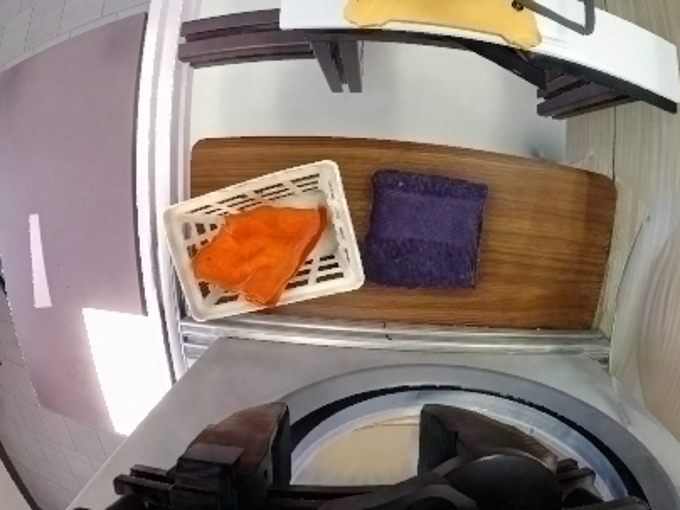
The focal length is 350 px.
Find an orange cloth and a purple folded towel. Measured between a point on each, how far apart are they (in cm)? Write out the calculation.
Orange cloth: pixel (280, 236), depth ~ 31.3 cm
Purple folded towel: pixel (425, 243), depth ~ 30.2 cm
Gap across the image ~ 12.8 cm
Depth gap = 31.3 - 30.2 = 1.1 cm
Total distance = sqrt(gap across the image**2 + depth gap**2) = sqrt(12.8**2 + 1.1**2) = 12.8 cm
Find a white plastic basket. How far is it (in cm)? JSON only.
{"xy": [179, 251], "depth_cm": 27.8}
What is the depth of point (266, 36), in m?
0.241
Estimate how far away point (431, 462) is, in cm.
7.7
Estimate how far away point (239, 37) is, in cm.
24.2
